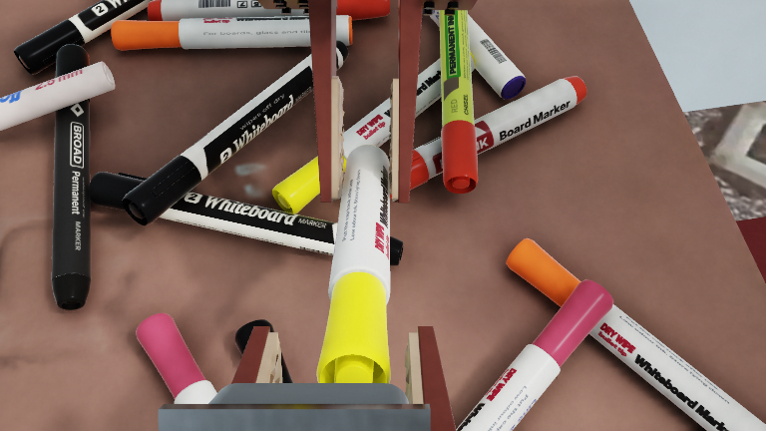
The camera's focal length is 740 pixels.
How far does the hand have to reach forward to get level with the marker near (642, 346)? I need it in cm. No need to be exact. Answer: about 11 centimetres
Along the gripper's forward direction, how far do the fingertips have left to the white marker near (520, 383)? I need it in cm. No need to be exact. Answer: about 9 centimetres
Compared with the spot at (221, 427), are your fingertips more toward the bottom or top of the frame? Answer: top
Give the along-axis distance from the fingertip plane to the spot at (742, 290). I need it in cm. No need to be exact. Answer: about 15 centimetres
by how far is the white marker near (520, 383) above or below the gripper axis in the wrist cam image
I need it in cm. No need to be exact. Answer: down by 7 centimetres
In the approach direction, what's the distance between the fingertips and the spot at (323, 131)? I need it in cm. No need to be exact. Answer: about 9 centimetres
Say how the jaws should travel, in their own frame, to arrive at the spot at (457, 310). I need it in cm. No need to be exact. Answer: right by 4 centimetres, then down by 7 centimetres, then forward by 14 centimetres
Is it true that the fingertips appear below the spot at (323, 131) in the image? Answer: yep
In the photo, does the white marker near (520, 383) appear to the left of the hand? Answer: nope
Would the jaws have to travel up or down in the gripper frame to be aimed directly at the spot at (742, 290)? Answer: down
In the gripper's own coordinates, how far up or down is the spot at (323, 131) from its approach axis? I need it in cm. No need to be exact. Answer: up by 3 centimetres
